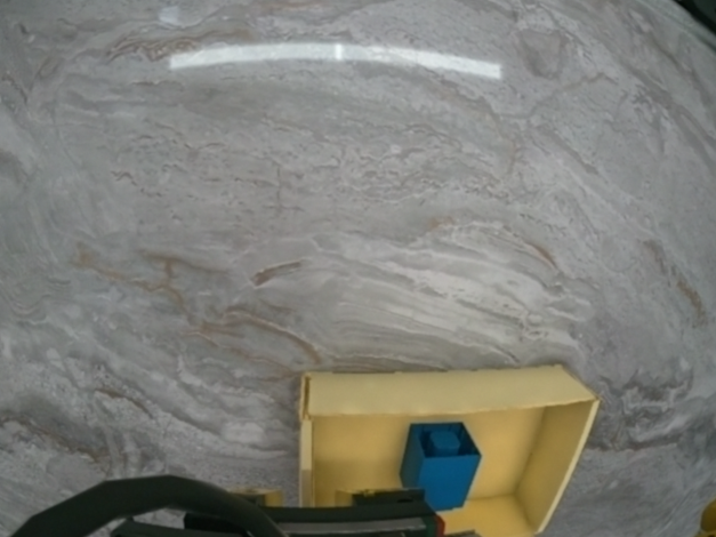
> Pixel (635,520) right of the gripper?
Yes
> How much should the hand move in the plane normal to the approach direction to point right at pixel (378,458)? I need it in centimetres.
The gripper should go 4.0 centimetres to the right and 1.4 centimetres up.
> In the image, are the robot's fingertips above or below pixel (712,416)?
In the image, the robot's fingertips are below pixel (712,416).
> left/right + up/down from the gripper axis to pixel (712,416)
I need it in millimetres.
To center pixel (712,416) on the tool axis, the gripper moves 403 millimetres to the right and 11 millimetres down.
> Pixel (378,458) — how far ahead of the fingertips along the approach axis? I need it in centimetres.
I'd say 2.8 centimetres.
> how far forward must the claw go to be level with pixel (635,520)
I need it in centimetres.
Estimated 7.9 centimetres.
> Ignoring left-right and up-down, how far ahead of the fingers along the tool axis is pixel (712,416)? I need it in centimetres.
3.0 centimetres or so.
